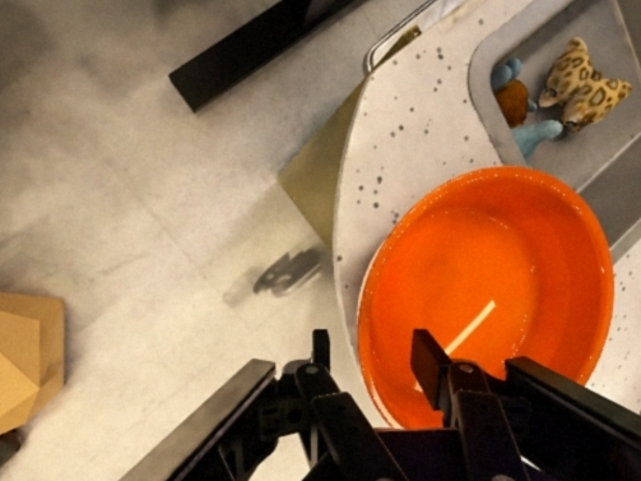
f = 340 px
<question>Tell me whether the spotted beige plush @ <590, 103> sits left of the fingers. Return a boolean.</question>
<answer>false</answer>
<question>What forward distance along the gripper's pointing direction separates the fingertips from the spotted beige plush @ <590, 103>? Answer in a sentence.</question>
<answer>The spotted beige plush @ <590, 103> is 0.141m ahead.</answer>
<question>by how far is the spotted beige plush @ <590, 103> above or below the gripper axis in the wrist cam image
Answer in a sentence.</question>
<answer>That's 0.139m up, gripper frame.</answer>
